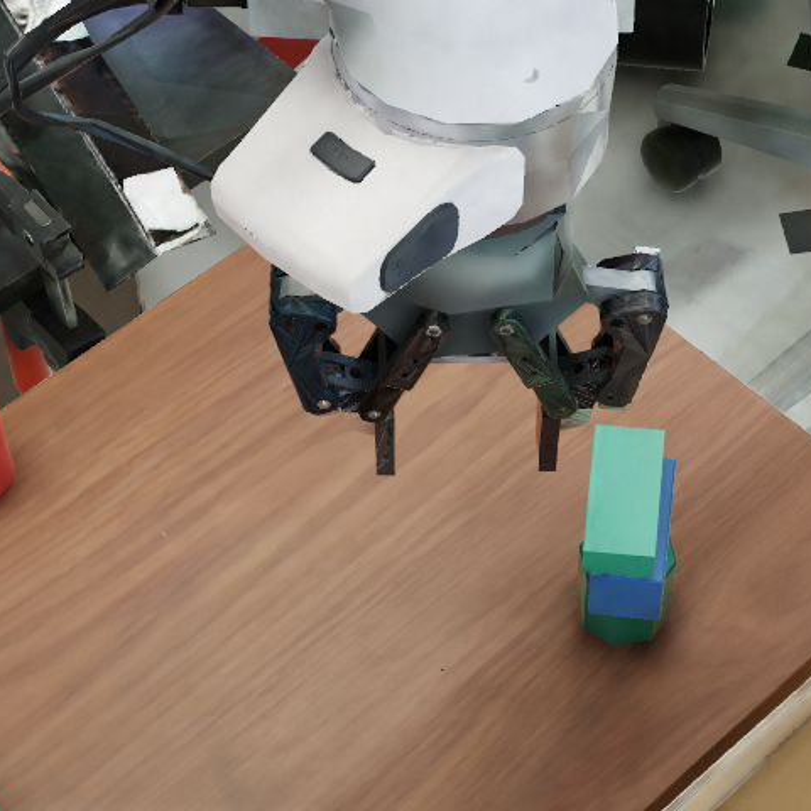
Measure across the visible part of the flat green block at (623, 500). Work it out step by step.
Physical span ≈ 2.7 cm
Endpoints: (588, 498), (658, 503)
Apparent span = √((658 − 588)² + (503 − 498)²) = 70 px
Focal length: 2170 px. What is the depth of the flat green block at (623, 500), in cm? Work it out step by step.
Distance from the camera = focal length × physical span / apparent span = 2170 × 2.7 / 70 = 83.7 cm
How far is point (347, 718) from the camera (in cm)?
87.9
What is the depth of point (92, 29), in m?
1.177
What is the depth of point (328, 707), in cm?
88.3
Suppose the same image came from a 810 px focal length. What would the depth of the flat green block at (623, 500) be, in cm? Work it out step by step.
Distance from the camera = focal length × physical span / apparent span = 810 × 2.7 / 70 = 31.2 cm
